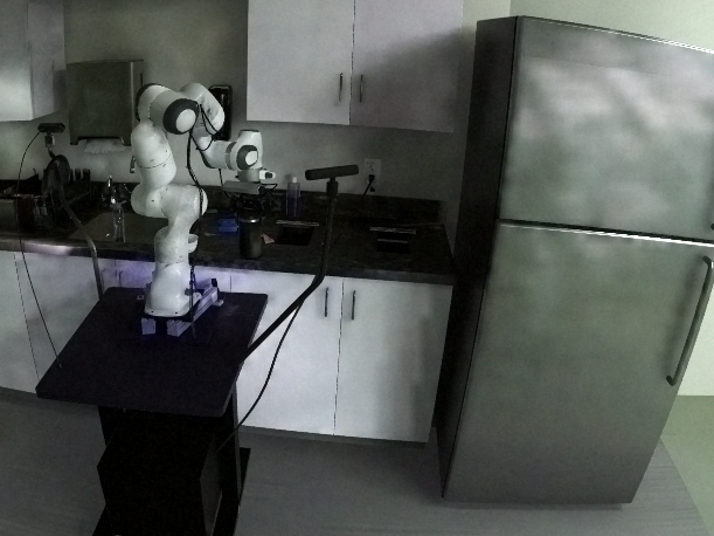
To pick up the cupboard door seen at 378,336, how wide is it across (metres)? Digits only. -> 0.40
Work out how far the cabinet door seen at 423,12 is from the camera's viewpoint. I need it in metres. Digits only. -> 1.97
